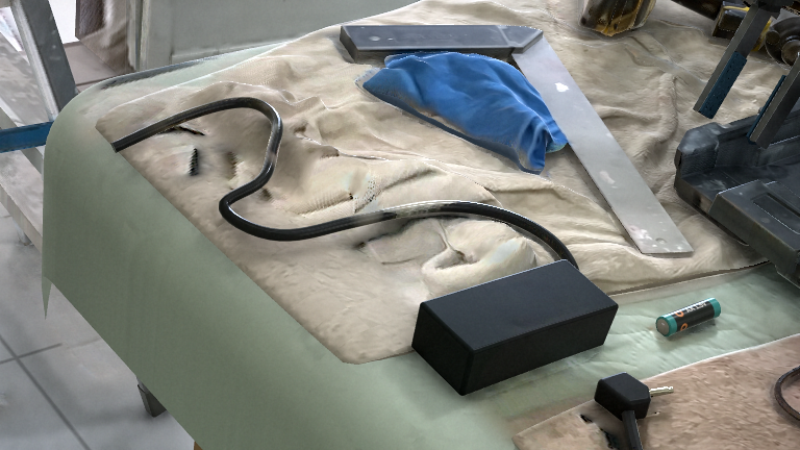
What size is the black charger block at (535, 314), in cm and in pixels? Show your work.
Physical size: about 12.8 cm
Edges: (420, 357), (602, 290)
Size in the image = sqrt((602 - 420)^2 + (357 - 290)^2) = 194 px
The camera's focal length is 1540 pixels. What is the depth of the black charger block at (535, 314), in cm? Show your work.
Distance from the camera = focal length * physical size / size in the image = 1540 * 12.8 / 194 = 101.6 cm
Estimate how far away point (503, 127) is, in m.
1.16
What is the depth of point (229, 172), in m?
1.09
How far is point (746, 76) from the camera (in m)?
1.34
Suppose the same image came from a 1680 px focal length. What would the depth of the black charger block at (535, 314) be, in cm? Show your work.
Distance from the camera = focal length * physical size / size in the image = 1680 * 12.8 / 194 = 110.8 cm
